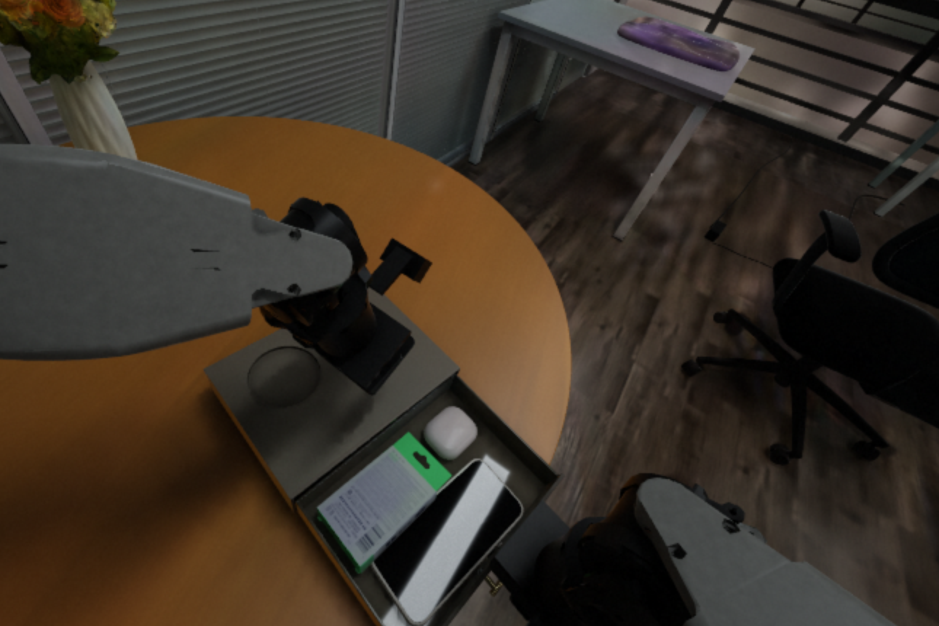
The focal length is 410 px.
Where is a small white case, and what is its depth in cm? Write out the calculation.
Location: (456, 430)
Opposite edges: (433, 448), (467, 415)
Span in the image = √((467 - 433)² + (448 - 415)²) = 47 px
Real span ≈ 5.8 cm
Depth = focal length × real span / span in the image = 410 × 5.8 / 47 = 50.6 cm
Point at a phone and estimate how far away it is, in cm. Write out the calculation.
Location: (481, 500)
Opposite edges: (393, 600), (501, 480)
Span in the image = √((501 - 393)² + (600 - 480)²) = 161 px
Real span ≈ 16.2 cm
Depth = focal length × real span / span in the image = 410 × 16.2 / 161 = 41.3 cm
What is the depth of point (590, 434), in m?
1.377
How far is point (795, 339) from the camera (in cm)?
124.5
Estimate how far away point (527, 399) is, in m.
0.565
